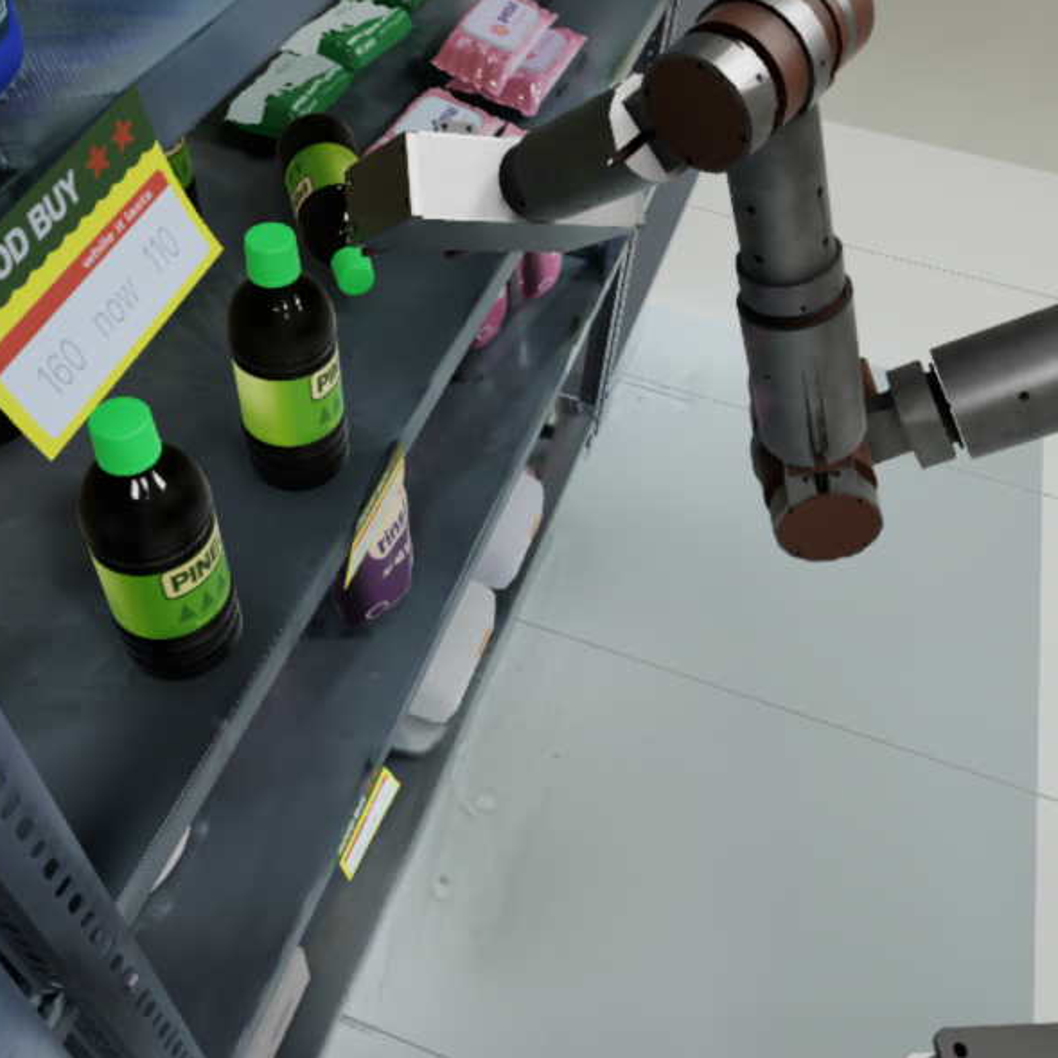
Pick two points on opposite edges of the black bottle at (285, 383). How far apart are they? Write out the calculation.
True span ≈ 6.4 cm
Endpoints: (237, 390), (341, 376)
Apparent span = sqrt((341 - 237)^2 + (390 - 376)^2) = 105 px
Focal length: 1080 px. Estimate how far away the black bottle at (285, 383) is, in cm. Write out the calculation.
Distance from the camera = focal length * true span / apparent span = 1080 * 6.4 / 105 = 65.8 cm
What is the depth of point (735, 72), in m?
0.424
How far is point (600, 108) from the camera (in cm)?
47.6
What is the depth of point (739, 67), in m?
0.425
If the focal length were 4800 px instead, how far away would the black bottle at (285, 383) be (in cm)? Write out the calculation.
Distance from the camera = focal length * true span / apparent span = 4800 * 6.4 / 105 = 292.6 cm
